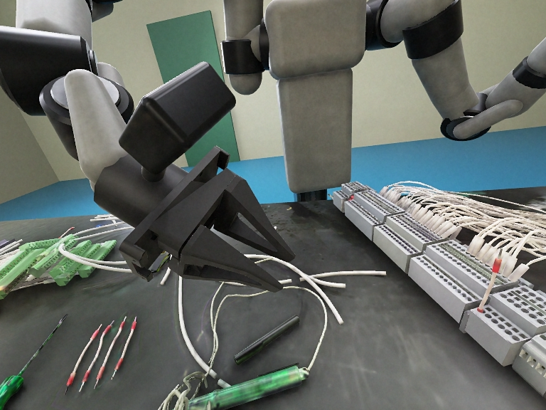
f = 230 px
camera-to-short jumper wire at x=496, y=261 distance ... 177 millimetres
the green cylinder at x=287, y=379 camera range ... 193 millimetres
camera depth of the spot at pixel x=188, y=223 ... 140 millimetres
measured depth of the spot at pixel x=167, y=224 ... 135 millimetres
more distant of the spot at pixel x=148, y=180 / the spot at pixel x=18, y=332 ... the spot at pixel x=18, y=332
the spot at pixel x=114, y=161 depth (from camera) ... 148 millimetres
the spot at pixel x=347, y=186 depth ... 445 millimetres
